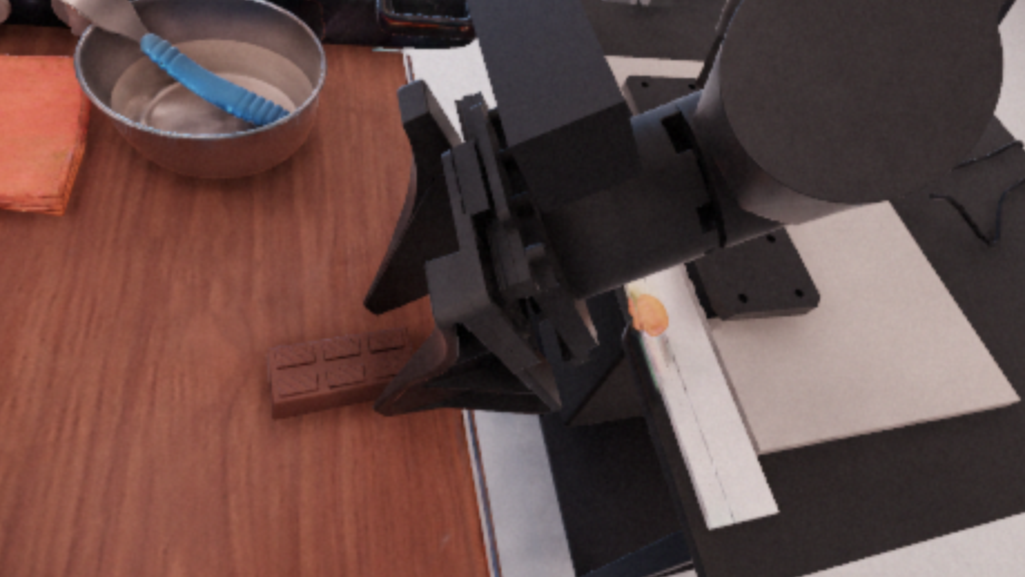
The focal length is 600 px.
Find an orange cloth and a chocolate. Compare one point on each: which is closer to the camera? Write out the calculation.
Orange cloth: pixel (18, 132), depth ~ 31.0 cm
Chocolate: pixel (304, 370), depth ~ 27.6 cm
Compare the depths: 27.6 < 31.0
Closer: chocolate
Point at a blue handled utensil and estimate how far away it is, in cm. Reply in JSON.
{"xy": [112, 5], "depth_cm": 31.8}
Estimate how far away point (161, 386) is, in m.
0.268
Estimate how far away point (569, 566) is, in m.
0.942
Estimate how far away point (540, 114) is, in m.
0.123
